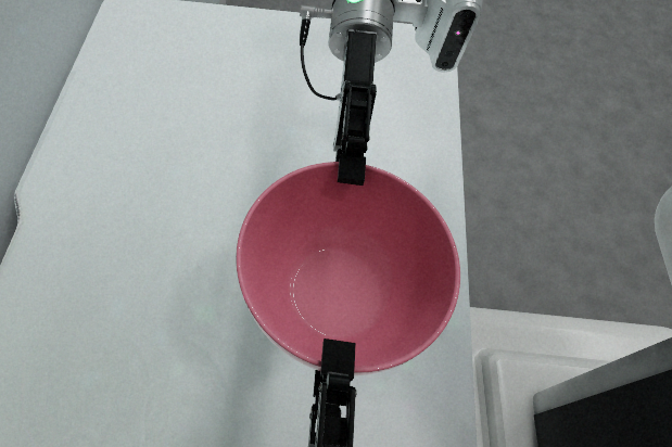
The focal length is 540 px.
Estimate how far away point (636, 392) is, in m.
0.663
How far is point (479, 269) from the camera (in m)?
1.450
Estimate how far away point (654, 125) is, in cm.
170.8
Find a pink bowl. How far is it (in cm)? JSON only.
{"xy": [395, 240], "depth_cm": 41.1}
